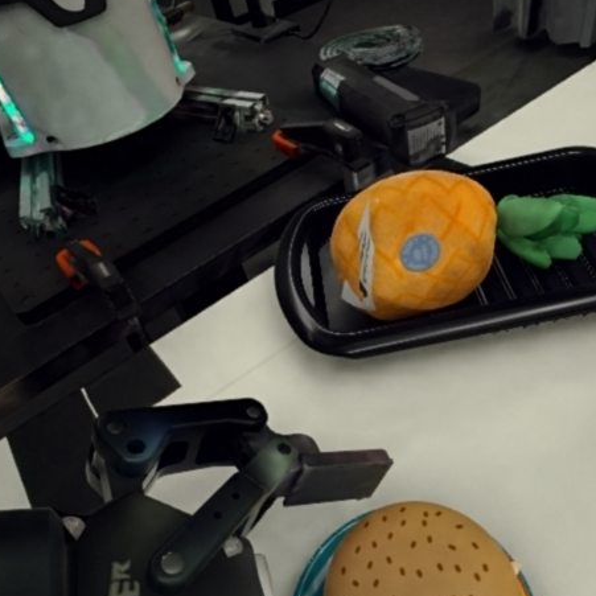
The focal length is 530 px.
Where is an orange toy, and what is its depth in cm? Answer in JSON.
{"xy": [410, 235], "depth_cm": 28.2}
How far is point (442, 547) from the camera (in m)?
0.171
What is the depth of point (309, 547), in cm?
24.9
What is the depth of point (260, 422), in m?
0.193
